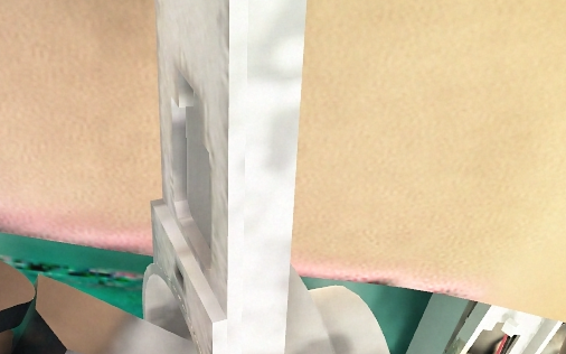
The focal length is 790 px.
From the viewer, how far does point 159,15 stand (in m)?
0.083

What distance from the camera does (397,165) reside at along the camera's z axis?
0.164m

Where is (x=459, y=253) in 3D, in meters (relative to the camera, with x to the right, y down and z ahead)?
(0.040, 0.017, 0.180)

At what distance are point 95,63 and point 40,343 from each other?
0.076 m

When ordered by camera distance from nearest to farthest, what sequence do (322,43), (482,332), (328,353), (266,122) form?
(266,122) → (328,353) → (322,43) → (482,332)

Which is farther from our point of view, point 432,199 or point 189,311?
point 432,199

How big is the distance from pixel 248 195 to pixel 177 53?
0.056 feet

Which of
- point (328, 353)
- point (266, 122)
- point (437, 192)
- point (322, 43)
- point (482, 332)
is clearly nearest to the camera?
point (266, 122)

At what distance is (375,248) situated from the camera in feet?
0.590

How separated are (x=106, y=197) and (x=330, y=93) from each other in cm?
5.6

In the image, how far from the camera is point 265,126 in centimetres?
7.0

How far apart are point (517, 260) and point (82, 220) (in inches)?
3.91

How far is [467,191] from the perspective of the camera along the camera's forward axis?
16.7cm

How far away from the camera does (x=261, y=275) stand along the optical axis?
7.9 centimetres

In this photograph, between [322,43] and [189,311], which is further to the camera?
[322,43]

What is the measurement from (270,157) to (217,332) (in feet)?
0.068

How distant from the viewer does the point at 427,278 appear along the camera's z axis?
186 millimetres

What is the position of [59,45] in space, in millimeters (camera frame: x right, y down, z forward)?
(-42, -25, 148)

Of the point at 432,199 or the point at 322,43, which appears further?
the point at 432,199

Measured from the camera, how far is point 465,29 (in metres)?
0.143

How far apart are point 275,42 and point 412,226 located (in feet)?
0.378

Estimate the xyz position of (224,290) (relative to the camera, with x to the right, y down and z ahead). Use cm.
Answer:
(-0.6, 1.1, 7.9)

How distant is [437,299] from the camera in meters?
0.269
